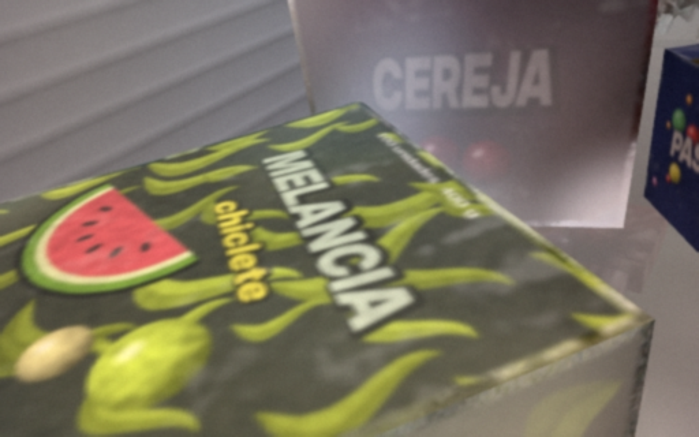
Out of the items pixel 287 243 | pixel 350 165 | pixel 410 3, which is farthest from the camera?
pixel 410 3

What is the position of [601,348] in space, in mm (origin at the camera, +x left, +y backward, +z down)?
(-39, -83, 20)

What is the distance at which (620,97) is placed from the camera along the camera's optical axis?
0.17 meters

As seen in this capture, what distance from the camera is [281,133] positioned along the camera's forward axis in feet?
0.59

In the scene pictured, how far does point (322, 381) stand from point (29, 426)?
0.05 metres

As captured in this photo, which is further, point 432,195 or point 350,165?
point 350,165

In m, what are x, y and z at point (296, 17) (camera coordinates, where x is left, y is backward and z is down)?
(0.019, -0.190, -0.072)

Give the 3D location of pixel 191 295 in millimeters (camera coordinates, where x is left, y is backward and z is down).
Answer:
(33, -112, 16)

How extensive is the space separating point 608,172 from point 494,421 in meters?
0.14

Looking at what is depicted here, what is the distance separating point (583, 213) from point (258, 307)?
14.5 centimetres

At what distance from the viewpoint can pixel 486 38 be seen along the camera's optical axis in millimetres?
176

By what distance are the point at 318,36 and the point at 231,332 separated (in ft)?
0.41

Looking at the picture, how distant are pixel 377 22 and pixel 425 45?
1.8 cm

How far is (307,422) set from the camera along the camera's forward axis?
8.0 centimetres

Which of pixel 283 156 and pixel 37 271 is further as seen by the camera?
pixel 283 156

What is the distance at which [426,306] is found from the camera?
9.7cm

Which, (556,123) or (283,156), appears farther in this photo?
(556,123)

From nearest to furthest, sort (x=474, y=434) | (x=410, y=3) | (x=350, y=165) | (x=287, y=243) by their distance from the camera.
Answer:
(x=474, y=434) → (x=287, y=243) → (x=350, y=165) → (x=410, y=3)

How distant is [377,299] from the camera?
0.10 metres

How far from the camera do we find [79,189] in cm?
16.7

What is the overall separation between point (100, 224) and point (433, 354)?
103 mm

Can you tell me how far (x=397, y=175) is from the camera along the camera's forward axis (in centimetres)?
14.1

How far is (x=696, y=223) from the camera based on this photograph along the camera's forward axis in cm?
18.0
